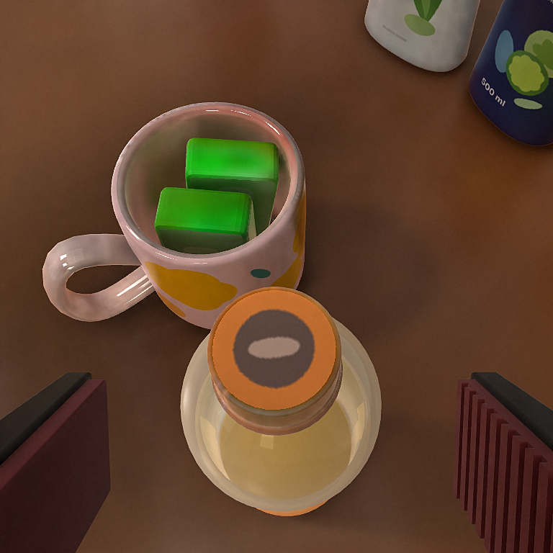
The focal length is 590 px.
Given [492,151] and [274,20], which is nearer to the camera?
[492,151]

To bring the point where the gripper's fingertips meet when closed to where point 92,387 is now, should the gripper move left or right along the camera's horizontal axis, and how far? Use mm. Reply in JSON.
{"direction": "left", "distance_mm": 32}

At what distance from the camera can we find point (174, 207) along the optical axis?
0.285 m

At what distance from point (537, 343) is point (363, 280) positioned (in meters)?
0.110

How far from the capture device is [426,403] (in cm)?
34.4

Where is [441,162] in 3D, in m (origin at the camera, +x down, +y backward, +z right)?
(-0.079, -0.408, 0.114)

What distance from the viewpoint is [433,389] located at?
0.347 meters

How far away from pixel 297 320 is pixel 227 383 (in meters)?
0.022

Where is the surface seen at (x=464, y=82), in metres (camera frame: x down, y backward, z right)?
(-0.143, -0.435, 0.139)

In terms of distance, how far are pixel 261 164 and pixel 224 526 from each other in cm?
19.5

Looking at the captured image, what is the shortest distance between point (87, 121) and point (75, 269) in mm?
185

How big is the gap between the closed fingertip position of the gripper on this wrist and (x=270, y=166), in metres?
0.206

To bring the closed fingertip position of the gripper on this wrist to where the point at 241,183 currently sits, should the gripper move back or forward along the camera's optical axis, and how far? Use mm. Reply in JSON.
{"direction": "forward", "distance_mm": 190}

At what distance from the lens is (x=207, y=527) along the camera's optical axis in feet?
1.053

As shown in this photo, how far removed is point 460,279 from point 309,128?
0.492 ft

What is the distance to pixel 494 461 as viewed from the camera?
8.6 cm

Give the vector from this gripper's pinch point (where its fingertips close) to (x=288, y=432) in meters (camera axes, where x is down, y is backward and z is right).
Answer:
(0.011, -0.039, 0.002)

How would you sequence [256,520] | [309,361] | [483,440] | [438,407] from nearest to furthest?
[483,440], [309,361], [256,520], [438,407]

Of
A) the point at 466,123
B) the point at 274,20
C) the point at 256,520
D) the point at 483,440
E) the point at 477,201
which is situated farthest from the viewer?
the point at 274,20

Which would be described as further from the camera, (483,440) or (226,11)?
(226,11)

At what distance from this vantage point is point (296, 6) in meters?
0.470

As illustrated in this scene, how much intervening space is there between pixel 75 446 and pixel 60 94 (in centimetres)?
41.0

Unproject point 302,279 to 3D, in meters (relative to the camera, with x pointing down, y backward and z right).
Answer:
(0.002, -0.377, 0.017)

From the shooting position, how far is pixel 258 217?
0.333m

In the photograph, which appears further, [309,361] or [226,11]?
[226,11]

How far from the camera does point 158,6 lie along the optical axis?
0.474 m

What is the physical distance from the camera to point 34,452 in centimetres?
7.4
